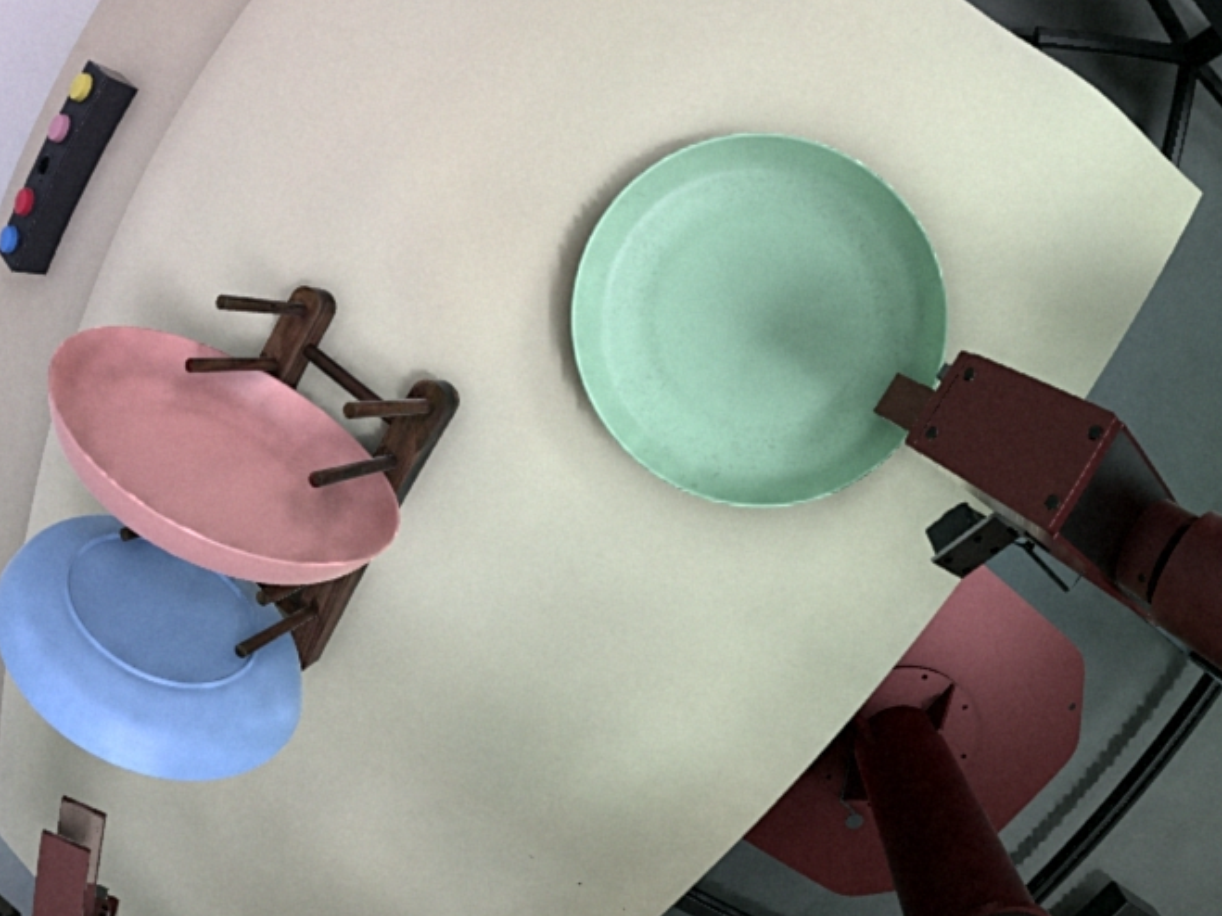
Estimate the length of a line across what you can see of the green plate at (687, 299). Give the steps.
Real size ≈ 19.6 cm
Opposite edges: (571, 319), (947, 319)
Size in the image = 947 − 571 = 376 px
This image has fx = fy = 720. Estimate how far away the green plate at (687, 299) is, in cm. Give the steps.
Distance from the camera = focal length × real size / size in the image = 720 × 19.6 / 376 = 37.5 cm
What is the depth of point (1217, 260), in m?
1.099
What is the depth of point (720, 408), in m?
0.381
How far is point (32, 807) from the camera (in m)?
0.459
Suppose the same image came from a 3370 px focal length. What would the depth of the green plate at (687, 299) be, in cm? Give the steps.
Distance from the camera = focal length × real size / size in the image = 3370 × 19.6 / 376 = 175.7 cm
